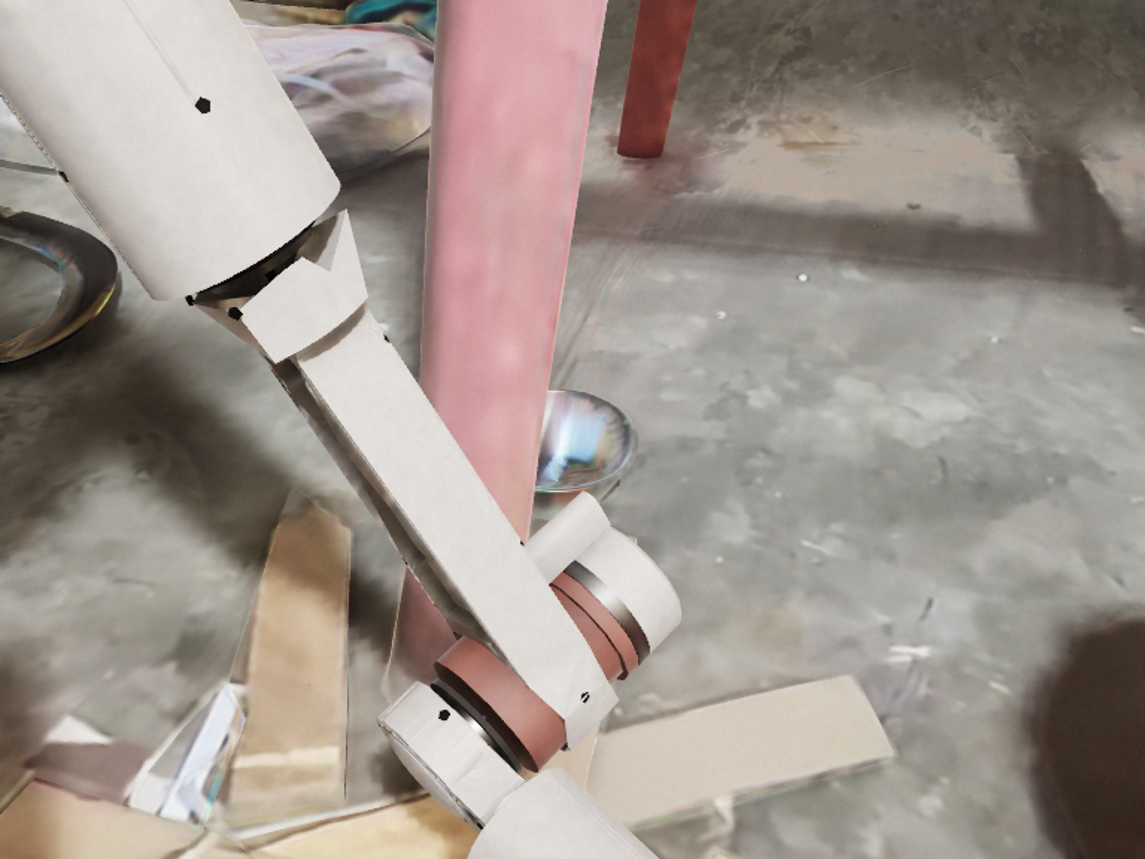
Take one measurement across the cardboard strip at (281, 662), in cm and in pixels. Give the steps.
Real size ≈ 5.5 cm
Opposite edges: (237, 655), (348, 674)
Size in the image = √((348 - 237)² + (674 - 655)²) = 113 px
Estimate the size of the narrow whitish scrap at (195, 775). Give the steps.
Real size ≈ 5.5 cm
Opposite edges: (160, 818), (244, 716)
Size in the image = √((244 - 160)² + (818 - 716)²) = 132 px
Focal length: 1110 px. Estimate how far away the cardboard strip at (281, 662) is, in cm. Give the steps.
Distance = focal length · real size / size in the image = 1110 · 5.5 / 113 = 54.0 cm
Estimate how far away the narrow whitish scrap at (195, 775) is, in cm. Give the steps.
Distance = focal length · real size / size in the image = 1110 · 5.5 / 132 = 46.2 cm
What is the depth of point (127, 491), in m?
0.631
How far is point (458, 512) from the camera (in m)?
0.299
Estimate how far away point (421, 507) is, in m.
0.293
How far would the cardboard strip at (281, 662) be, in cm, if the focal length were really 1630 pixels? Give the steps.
Distance = focal length · real size / size in the image = 1630 · 5.5 / 113 = 79.3 cm
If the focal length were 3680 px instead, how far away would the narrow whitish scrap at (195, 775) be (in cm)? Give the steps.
Distance = focal length · real size / size in the image = 3680 · 5.5 / 132 = 153.3 cm
